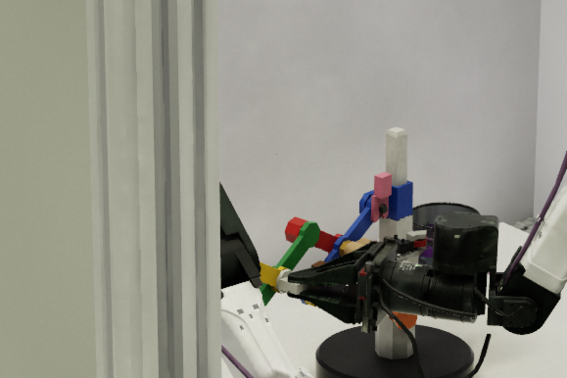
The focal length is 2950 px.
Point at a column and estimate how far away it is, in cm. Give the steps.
Pixel: (401, 162)
Edge pixels: (396, 127), (396, 187)
Apparent size = 187 - 127 = 60 px
True size ~ 7.0 cm
Distance from the camera = focal length * true size / apparent size = 2950 * 7.0 / 60 = 344.2 cm
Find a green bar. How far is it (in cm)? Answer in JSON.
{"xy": [298, 246], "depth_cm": 334.6}
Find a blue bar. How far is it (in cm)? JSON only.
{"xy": [355, 234], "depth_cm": 341.9}
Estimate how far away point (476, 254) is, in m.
3.26
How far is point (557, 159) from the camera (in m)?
4.03
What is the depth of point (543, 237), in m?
3.24
